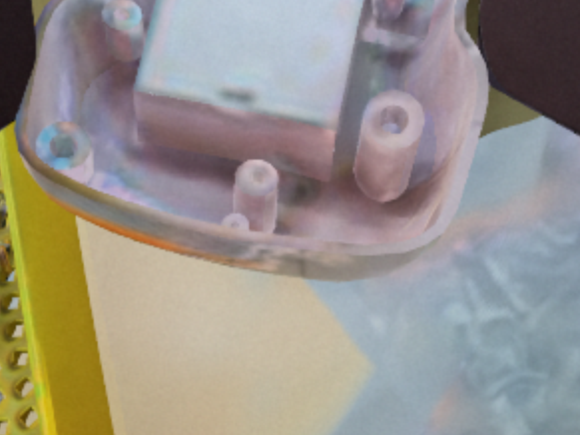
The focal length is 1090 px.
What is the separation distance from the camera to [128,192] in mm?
143

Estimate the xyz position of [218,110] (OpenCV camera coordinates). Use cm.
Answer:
(-0.9, -1.3, 13.6)

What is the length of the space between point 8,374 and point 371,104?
0.418 feet

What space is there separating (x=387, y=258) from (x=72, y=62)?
0.169 feet

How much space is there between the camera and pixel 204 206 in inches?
5.61

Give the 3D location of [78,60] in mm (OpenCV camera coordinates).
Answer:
(-28, -21, 147)

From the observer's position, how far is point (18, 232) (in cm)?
21.0

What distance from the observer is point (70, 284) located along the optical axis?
9.06 inches

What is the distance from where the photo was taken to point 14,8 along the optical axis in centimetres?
12.7

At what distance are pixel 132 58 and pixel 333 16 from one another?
2.7cm

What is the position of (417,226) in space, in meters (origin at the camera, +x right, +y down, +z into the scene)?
(0.016, 0.001, 0.138)

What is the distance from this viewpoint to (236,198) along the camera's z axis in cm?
13.5

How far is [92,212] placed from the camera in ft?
0.422

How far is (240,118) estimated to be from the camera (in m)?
0.137

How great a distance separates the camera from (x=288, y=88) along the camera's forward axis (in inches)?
5.40

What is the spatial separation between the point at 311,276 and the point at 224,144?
2.3 centimetres
